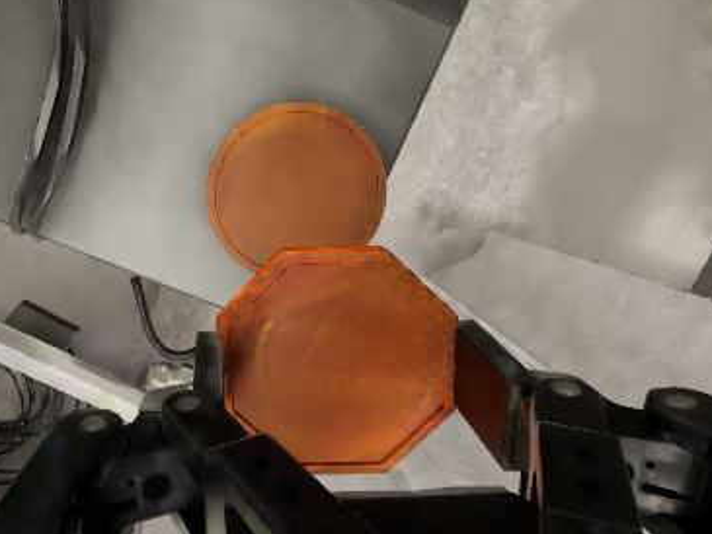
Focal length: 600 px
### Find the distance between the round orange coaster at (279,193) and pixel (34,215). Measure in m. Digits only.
0.090

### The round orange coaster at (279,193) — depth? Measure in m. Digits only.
0.223

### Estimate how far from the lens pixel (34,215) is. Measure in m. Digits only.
0.194

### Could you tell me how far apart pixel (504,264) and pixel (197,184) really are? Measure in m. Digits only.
0.849

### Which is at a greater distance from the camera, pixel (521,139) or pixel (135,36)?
pixel (521,139)

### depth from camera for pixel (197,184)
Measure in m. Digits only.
0.218

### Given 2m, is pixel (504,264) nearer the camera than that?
yes

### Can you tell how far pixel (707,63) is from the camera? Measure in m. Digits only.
1.200

